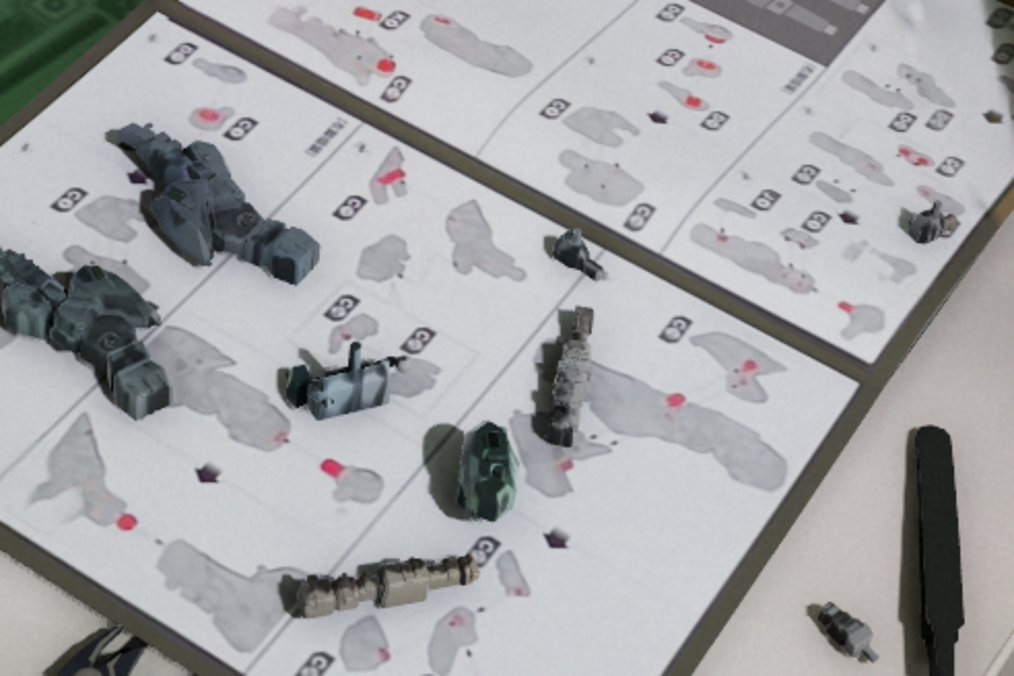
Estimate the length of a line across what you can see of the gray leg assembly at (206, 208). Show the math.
Actual size ~ 2.4 cm
Opposite edges: (175, 243), (232, 181)
Apparent size = sqrt((232 - 175)**2 + (243 - 181)**2) = 84 px
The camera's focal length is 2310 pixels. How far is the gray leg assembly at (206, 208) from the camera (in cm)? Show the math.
Distance from the camera = focal length * actual size / apparent size = 2310 * 2.4 / 84 = 66.0 cm
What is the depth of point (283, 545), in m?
0.58
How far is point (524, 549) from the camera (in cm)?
58.3
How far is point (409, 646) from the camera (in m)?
0.56
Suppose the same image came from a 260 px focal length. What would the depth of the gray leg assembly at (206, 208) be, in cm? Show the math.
Distance from the camera = focal length * actual size / apparent size = 260 * 2.4 / 84 = 7.4 cm
